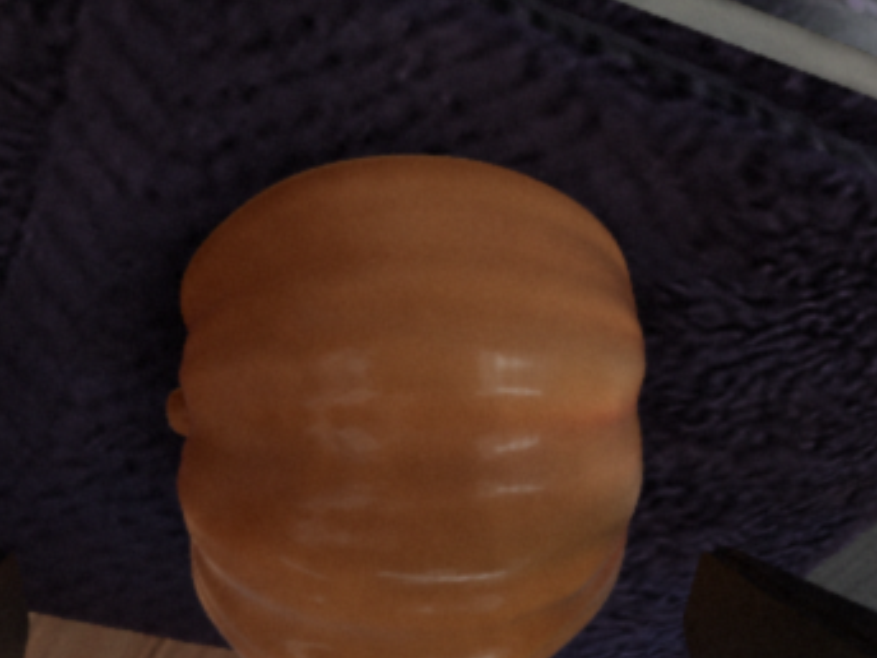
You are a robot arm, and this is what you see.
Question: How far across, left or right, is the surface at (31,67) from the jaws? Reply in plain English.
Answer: Something like 27 millimeters left.

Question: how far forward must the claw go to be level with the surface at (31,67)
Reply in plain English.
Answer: That'd be 17 millimeters.

